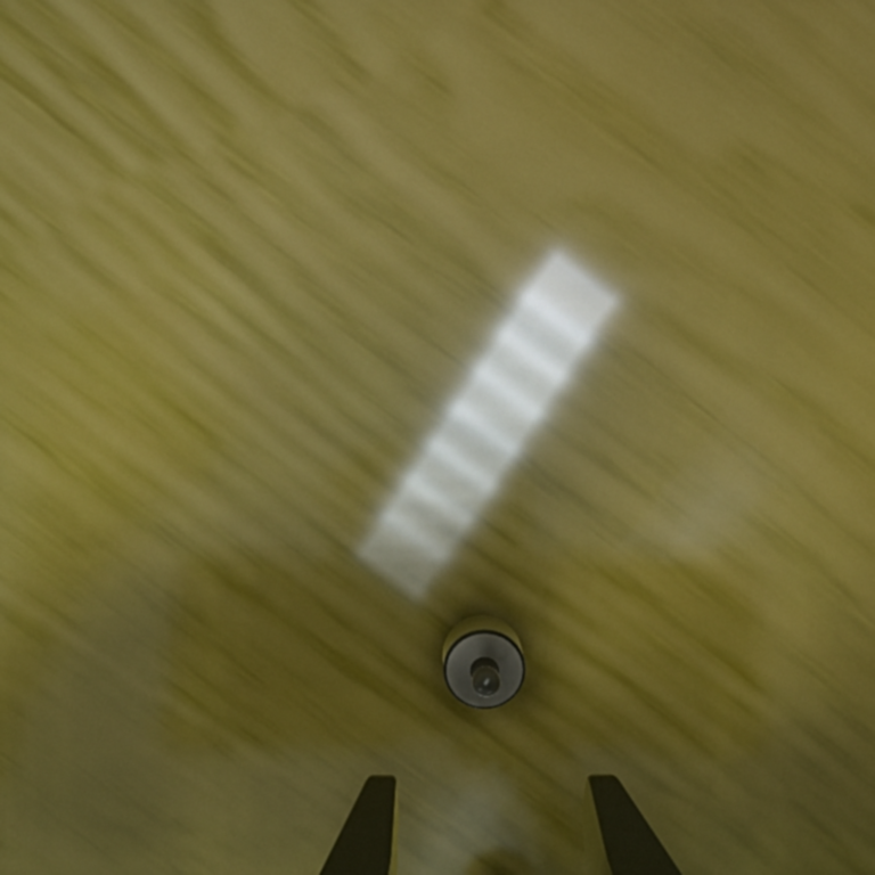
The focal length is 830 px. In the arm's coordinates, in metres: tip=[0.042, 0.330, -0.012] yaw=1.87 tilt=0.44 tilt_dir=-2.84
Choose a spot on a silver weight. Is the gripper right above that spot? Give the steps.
Silver weight: pixel (476, 677)
Where the gripper would land: (478, 693)
Offset right in the image: about -0.001 m
Offset up in the image: about 0.009 m
Image right, in the arm's axes = (cos(yaw), sin(yaw)) = (cos(1.87), sin(1.87)) = (-0.295, 0.956)
Image up, in the arm's axes = (-sin(yaw), cos(yaw)) = (-0.956, -0.295)
Move = offset right * image right + offset up * image up = -0.001 * (-0.295, 0.956) + 0.009 * (-0.956, -0.295) = (-0.008, -0.004) m
Goal = tip + move = (0.042, 0.330) + (-0.008, -0.004) = (0.034, 0.326) m
Distance to move = sqrt((-0.008)^2 + (-0.004)^2) = 0.009 m
Lined up (within 0.02 m)? 0.009 < 0.02, so yes
